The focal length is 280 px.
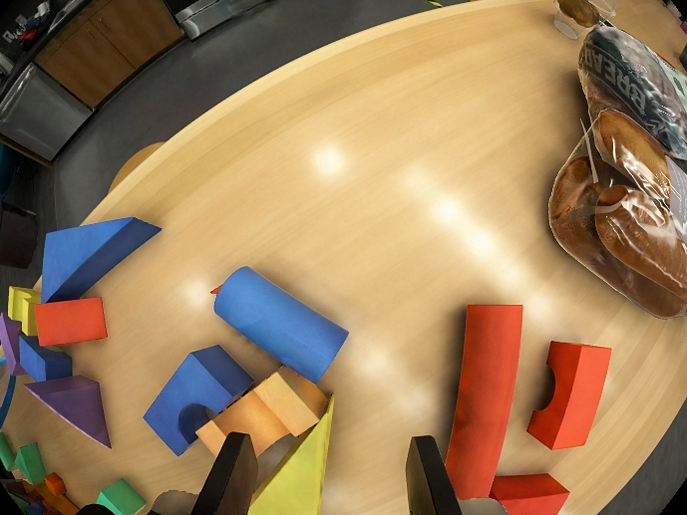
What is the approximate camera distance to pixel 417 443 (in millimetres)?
70

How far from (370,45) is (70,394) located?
16.63 inches

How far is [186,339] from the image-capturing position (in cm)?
18.7

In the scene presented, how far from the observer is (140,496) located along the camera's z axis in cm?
16.3

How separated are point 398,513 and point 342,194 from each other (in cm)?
25.2

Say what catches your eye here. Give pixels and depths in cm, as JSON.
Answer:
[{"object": "blue cylinder block", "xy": [265, 326], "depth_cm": 14.7}, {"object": "blue arch block", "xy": [214, 389], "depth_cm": 14.3}, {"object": "blue wedge block", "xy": [72, 278], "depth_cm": 16.7}, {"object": "bread loaf", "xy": [621, 238], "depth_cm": 11.4}]

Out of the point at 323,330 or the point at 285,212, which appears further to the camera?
the point at 285,212

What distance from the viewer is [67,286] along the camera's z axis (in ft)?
0.56

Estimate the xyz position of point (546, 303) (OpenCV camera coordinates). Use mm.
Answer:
(153, 36, 175)

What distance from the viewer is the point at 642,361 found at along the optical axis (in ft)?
0.51

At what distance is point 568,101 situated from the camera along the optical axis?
0.654 ft

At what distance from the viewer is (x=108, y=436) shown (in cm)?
17.4

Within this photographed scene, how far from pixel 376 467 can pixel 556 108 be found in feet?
1.16

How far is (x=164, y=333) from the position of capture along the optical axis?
0.617 feet

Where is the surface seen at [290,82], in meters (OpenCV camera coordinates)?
(-0.046, -0.154, 0.214)

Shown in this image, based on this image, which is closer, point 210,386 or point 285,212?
point 210,386

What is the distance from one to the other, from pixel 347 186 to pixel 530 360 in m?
0.19
